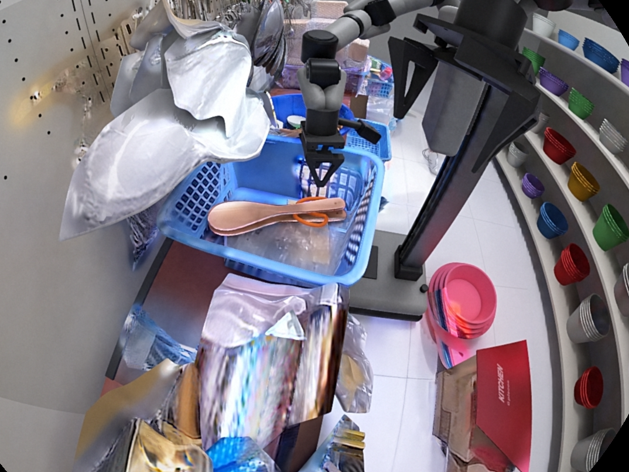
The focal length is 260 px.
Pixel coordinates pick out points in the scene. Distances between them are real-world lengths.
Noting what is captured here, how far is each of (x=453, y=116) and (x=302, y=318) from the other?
60.8 centimetres

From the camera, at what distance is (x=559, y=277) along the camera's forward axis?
129.2cm

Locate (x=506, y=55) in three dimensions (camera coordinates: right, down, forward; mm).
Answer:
(131, -118, 111)

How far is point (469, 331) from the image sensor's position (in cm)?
110.8

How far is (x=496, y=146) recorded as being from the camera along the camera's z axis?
0.15m

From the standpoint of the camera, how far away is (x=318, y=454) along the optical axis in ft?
1.77

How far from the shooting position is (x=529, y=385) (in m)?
0.70

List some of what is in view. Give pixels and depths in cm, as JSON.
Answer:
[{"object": "wooden rice paddle", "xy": [238, 211], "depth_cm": 57.7}]

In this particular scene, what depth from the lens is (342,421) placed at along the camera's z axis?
0.61 m

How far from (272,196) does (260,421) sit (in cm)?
52.1

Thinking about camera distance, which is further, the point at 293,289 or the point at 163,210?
the point at 163,210

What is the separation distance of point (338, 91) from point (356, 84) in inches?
31.10

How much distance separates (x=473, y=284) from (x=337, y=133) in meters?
1.34

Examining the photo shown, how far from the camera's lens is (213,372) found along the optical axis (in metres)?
0.32

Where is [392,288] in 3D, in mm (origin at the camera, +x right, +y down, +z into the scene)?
(383, 258, 1232)

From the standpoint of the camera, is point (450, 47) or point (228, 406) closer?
point (450, 47)

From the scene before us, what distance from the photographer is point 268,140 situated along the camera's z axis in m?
0.58

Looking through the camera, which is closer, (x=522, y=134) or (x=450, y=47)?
(x=522, y=134)
